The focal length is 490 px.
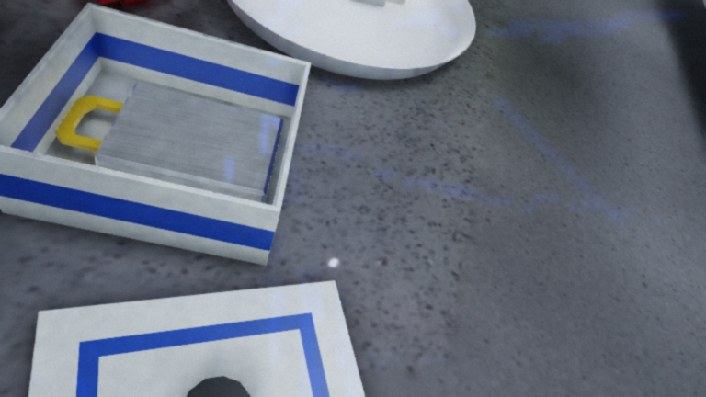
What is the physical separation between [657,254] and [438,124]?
0.146 metres

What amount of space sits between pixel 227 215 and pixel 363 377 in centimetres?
8.1

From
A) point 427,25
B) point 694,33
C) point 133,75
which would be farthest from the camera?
point 694,33

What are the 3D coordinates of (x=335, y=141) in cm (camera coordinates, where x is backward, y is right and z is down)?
(-26.8, -1.0, -3.1)

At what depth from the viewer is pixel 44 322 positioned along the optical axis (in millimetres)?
164

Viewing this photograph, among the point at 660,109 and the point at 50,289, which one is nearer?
the point at 50,289

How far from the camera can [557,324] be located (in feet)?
0.759

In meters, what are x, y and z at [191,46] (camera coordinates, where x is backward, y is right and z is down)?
(-0.234, -0.077, -0.073)

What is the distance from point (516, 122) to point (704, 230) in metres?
0.134

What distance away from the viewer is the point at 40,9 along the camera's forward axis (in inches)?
10.61

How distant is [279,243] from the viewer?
0.715 feet

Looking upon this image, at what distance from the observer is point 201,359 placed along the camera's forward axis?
17.0 centimetres

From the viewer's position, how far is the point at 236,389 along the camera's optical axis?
14.9 cm

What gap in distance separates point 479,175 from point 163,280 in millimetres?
178

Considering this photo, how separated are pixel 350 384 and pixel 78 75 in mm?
181

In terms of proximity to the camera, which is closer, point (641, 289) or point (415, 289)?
point (415, 289)

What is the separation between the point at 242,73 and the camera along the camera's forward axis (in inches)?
9.61

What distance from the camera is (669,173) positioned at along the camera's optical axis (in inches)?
13.32

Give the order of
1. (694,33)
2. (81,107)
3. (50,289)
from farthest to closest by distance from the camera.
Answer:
(694,33), (81,107), (50,289)

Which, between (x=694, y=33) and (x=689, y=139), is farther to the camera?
(x=694, y=33)

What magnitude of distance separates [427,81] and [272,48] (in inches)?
4.09

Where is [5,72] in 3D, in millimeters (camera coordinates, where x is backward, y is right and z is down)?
(-236, -167, -61)

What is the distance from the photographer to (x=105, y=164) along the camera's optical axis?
0.651 feet
